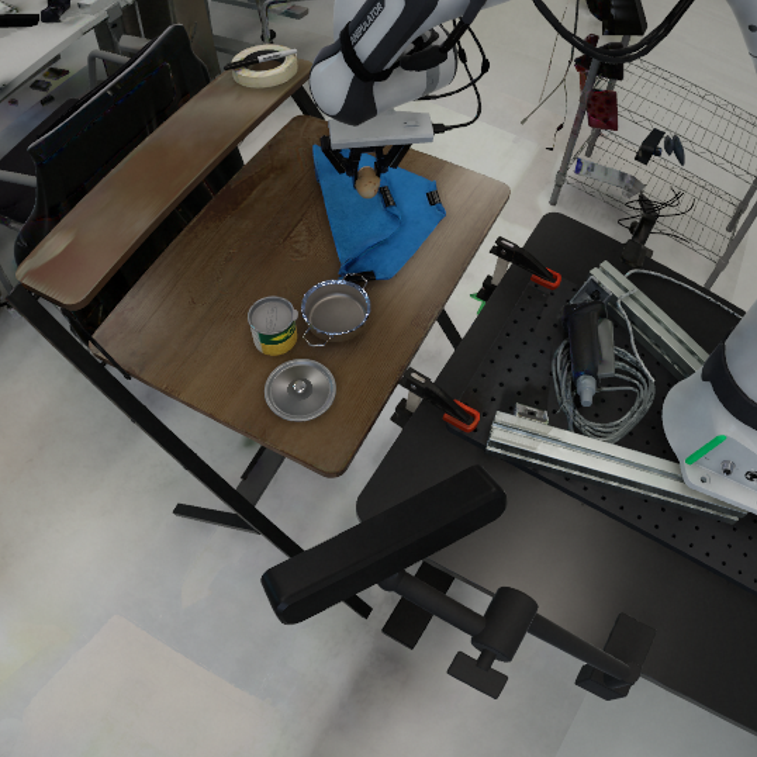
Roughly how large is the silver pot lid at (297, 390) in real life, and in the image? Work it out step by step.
True span ≈ 9.8 cm
Edges: (264, 390), (335, 390)
Span in pixels = 335 − 264 = 71 px
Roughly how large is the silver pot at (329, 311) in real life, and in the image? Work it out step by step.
True span ≈ 9.9 cm
Edges: (302, 315), (369, 303)
Span in pixels = √((369 − 302)² + (315 − 303)²) = 68 px
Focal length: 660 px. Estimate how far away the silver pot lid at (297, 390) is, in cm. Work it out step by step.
Depth = focal length × true span / span in pixels = 660 × 9.8 / 71 = 91.1 cm
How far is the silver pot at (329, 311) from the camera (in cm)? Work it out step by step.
Depth = focal length × true span / span in pixels = 660 × 9.9 / 68 = 96.1 cm
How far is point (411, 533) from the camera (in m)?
0.423
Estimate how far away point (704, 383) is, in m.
0.663
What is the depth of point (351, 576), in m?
0.415
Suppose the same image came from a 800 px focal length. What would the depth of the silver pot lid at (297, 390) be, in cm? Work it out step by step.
Depth = focal length × true span / span in pixels = 800 × 9.8 / 71 = 110.4 cm
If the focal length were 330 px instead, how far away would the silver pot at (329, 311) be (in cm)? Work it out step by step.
Depth = focal length × true span / span in pixels = 330 × 9.9 / 68 = 48.0 cm
